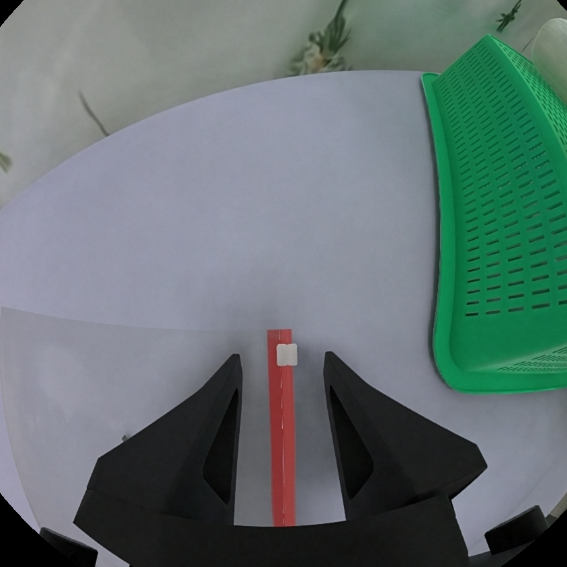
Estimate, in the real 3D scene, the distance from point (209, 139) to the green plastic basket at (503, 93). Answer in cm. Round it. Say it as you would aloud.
Twenty-four centimetres.

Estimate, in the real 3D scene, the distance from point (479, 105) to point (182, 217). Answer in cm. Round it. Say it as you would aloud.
Twenty-five centimetres.

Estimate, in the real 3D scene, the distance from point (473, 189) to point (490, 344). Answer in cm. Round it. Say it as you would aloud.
Eleven centimetres.

